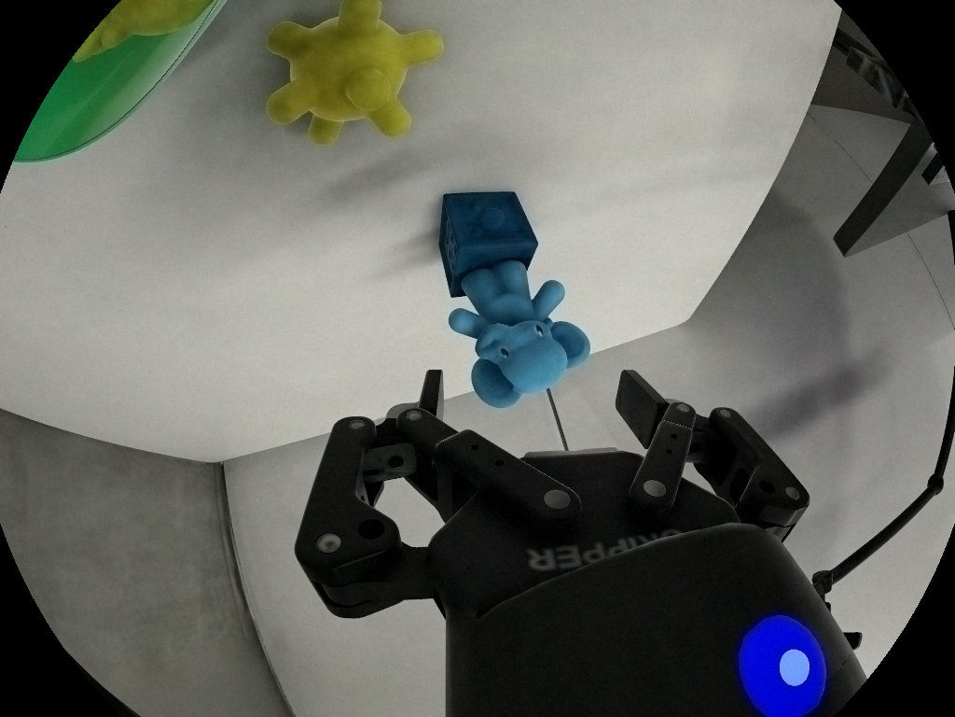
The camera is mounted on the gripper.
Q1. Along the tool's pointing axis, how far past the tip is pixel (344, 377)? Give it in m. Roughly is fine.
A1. About 0.27 metres.

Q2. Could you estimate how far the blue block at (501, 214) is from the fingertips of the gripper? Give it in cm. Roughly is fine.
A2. About 12 centimetres.

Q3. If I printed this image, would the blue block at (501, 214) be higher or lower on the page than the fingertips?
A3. Higher.

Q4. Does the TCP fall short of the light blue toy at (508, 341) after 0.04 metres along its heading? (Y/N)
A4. N.

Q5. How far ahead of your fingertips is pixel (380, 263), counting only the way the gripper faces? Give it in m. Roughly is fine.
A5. About 0.13 metres.

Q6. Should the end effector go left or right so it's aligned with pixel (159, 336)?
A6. Left.

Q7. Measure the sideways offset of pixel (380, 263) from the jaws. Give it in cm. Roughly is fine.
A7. Left by 10 centimetres.

